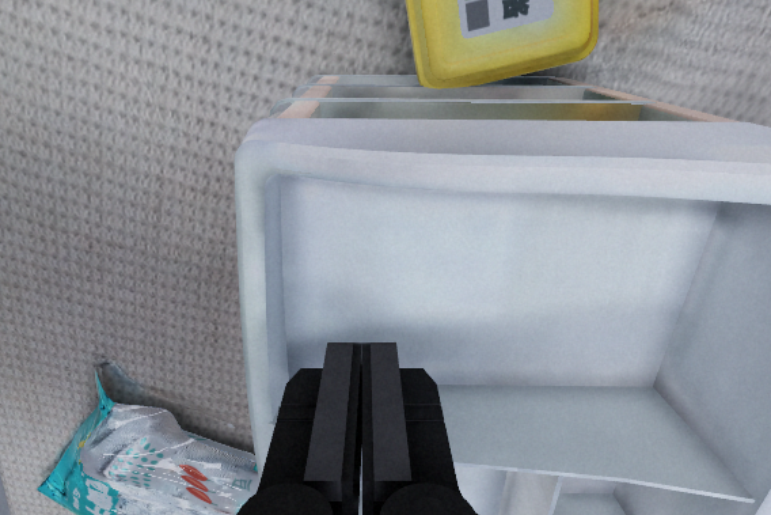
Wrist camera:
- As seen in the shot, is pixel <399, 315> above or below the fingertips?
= above
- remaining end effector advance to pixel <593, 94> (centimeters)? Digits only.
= 18.3
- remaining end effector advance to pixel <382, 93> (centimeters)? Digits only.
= 19.7
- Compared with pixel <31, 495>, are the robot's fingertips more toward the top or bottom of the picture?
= top
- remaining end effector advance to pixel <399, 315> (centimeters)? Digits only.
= 7.3
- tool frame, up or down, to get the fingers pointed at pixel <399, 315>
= down
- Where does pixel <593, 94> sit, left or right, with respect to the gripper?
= right
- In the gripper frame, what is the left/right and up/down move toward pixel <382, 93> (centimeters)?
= right by 0.7, up by 3.5
